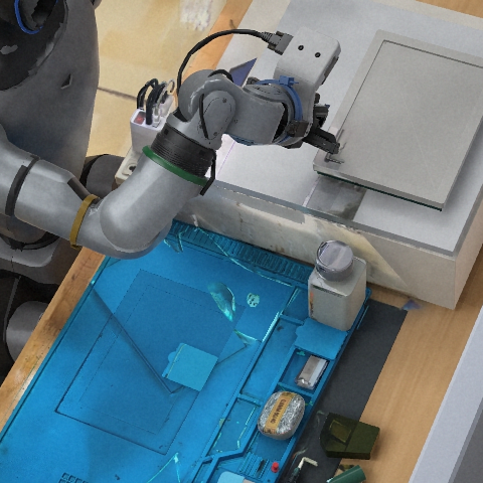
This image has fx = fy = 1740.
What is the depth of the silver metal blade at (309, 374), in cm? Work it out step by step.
Actual size ≈ 3.4 cm
Endpoints: (304, 384), (318, 358)
Size in the image = √((318 − 304)² + (384 − 358)²) = 30 px
Distance from the camera = focal length × actual size ÷ size in the image = 1740 × 3.4 ÷ 30 = 197.2 cm
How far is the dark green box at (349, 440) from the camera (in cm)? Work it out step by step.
Actual size ≈ 5.9 cm
Endpoints: (321, 432), (374, 448)
Size in the image = √((374 − 321)² + (448 − 432)²) = 55 px
Distance from the camera = focal length × actual size ÷ size in the image = 1740 × 5.9 ÷ 55 = 186.7 cm
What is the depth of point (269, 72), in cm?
198.8
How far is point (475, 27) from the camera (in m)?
2.00
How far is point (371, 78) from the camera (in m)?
1.94
